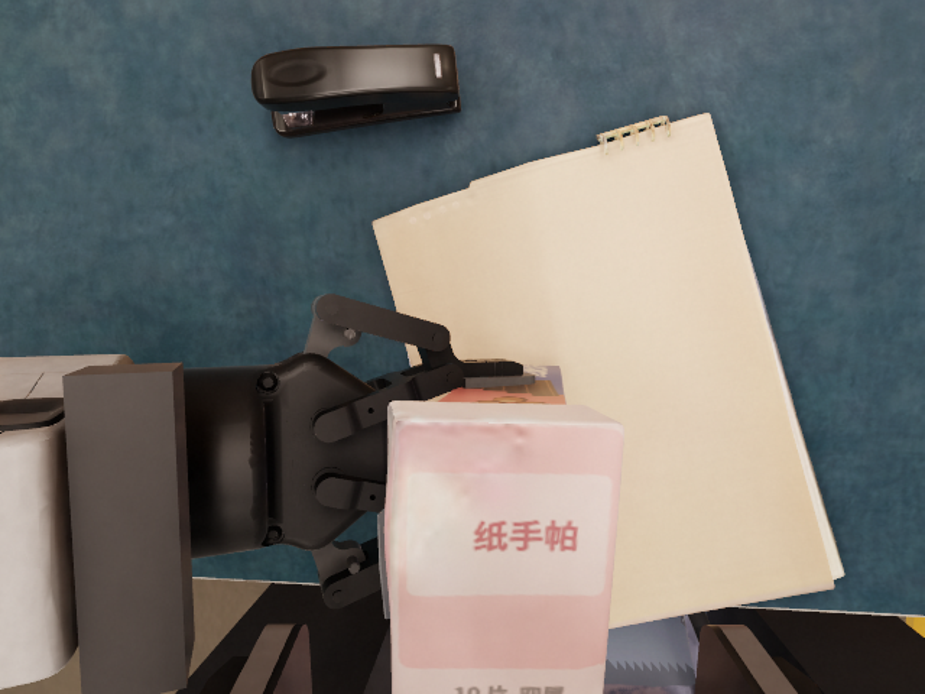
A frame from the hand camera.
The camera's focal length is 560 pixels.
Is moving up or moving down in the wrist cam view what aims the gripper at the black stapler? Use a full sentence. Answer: To face the black stapler head-on, the arm should shift in its camera frame up.
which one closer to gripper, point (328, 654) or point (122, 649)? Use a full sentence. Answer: Of the two candidates, point (328, 654) and point (122, 649), the one nearest the TCP is point (122, 649).
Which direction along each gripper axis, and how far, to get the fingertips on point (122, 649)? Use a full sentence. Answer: In the end effector's own frame, reaching point (122, 649) takes a move of 10.0 centimetres left, 3.0 centimetres down and 3.9 centimetres forward.
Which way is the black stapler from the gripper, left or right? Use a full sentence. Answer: To bring the tool in line with the black stapler, nudge it left.
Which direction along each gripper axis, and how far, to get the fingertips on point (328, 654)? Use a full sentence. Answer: Measured from the fingertips in the tool frame, point (328, 654) lies 12.1 centimetres left, 26.5 centimetres down and 32.2 centimetres forward.
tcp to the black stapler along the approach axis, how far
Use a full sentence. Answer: The axial distance from the jaws to the black stapler is 23.4 centimetres.
